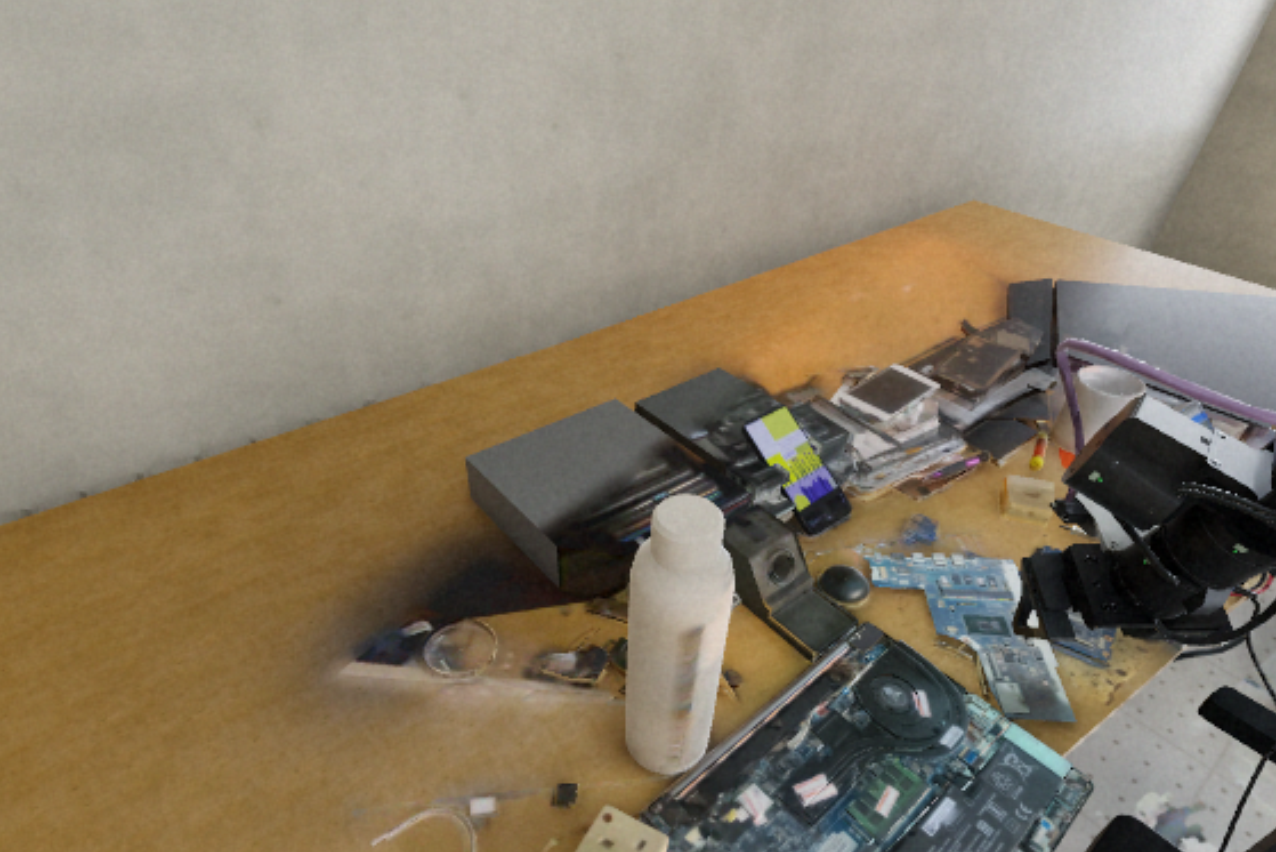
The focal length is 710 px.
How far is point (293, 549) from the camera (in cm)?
79.2
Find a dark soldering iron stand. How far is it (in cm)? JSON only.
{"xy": [774, 585], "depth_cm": 73.6}
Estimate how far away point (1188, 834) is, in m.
1.36
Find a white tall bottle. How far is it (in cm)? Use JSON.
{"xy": [672, 661], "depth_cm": 50.3}
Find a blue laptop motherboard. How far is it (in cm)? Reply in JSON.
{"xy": [962, 590], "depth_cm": 76.8}
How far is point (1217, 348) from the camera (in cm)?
118.1
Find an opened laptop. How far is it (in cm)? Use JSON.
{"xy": [838, 834], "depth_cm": 55.7}
